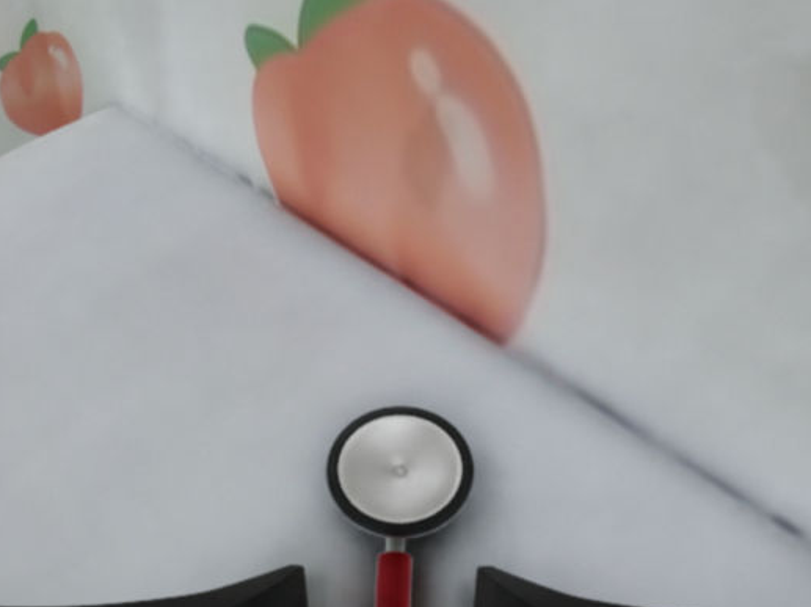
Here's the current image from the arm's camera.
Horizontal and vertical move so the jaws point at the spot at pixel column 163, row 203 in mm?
138 mm to the left, 125 mm up
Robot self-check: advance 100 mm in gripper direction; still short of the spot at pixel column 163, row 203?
yep
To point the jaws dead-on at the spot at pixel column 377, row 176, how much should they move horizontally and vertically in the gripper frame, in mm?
6 mm to the left, 109 mm up
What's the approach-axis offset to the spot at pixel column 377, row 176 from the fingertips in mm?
75 mm
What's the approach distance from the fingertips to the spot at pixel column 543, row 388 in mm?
58 mm
